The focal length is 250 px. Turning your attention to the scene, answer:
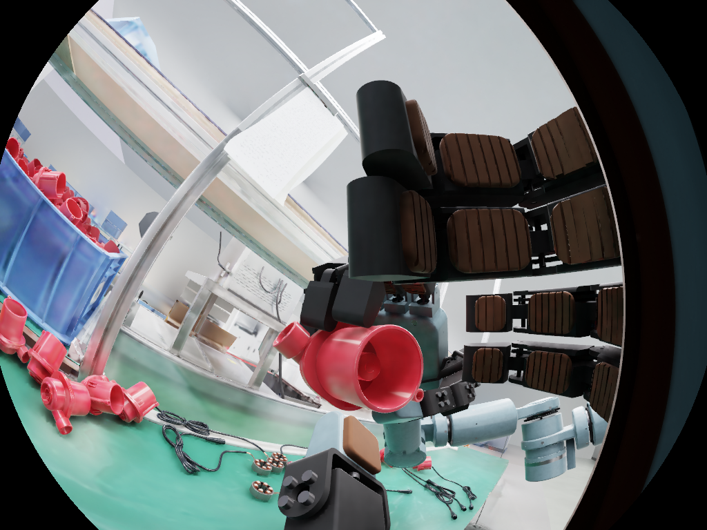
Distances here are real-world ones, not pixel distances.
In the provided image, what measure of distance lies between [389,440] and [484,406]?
0.547 feet

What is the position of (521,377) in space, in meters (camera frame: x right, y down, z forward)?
(0.087, 0.058, 0.101)

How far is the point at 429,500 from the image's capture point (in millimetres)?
408

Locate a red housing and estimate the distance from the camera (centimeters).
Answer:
[340,370], 11.2 centimeters

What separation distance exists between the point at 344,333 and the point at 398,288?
8.0 cm

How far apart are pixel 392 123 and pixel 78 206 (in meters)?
0.504

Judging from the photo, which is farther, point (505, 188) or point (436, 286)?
point (436, 286)

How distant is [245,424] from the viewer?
0.525 metres

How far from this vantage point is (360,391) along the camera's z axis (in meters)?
0.102

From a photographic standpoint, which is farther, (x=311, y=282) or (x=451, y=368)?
(x=451, y=368)

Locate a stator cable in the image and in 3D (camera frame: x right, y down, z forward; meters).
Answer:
(180, 455), at (-0.242, 0.266, 0.224)

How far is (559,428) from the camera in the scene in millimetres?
241

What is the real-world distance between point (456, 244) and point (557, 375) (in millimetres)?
78

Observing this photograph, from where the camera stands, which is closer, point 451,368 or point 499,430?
point 451,368

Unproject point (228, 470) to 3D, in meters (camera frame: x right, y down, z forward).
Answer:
(-0.199, 0.328, 0.273)

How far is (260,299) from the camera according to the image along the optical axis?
100.2 cm

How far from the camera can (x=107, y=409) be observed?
0.174m

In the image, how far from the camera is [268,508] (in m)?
0.224

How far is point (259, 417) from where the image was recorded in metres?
0.633
